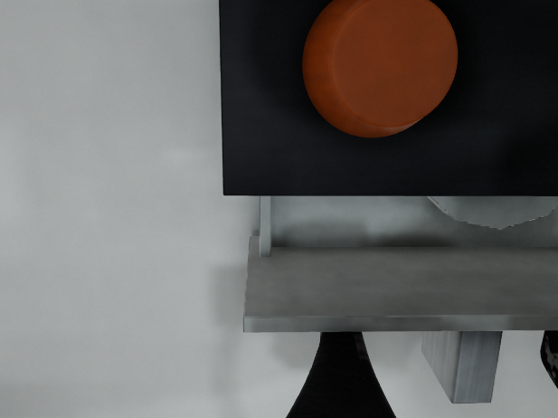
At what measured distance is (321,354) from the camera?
0.283ft

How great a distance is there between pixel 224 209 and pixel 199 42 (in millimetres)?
47

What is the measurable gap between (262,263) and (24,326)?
8.6 centimetres

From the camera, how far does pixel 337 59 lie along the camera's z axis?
0.212 ft

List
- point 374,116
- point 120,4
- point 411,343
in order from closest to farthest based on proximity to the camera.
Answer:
point 374,116 → point 120,4 → point 411,343

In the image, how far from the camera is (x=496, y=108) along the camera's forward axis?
7.8 centimetres

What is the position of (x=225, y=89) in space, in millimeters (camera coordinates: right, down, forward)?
(-9, -19, 75)

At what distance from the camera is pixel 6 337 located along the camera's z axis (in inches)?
5.86

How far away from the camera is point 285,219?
0.414 ft

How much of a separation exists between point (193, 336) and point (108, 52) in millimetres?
89

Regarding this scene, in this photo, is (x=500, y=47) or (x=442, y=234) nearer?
(x=500, y=47)

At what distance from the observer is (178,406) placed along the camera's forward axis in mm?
158

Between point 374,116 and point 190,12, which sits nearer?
point 374,116

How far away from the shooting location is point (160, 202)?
138 mm

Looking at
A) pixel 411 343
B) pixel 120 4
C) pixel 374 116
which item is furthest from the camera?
pixel 411 343

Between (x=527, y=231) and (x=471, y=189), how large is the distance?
0.060 metres

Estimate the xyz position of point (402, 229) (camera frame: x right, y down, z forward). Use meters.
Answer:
(0.034, 0.006, 0.128)

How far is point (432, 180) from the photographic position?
81 millimetres

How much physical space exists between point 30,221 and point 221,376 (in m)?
0.077

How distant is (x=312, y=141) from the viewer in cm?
7.8

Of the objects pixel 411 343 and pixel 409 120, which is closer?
pixel 409 120

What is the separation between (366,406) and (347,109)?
4.4 cm

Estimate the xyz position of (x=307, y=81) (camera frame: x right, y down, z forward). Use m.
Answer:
(0.005, -0.020, 0.074)
